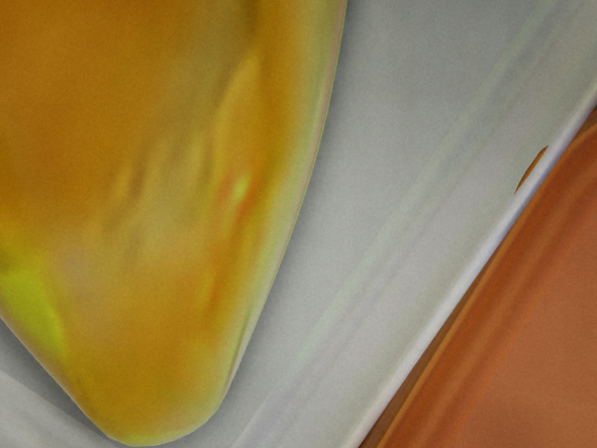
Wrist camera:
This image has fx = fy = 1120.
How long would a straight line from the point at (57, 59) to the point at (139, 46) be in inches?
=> 0.5 inches
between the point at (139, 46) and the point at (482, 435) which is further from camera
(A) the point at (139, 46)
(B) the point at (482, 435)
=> B
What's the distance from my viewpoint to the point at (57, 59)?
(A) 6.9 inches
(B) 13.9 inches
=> A
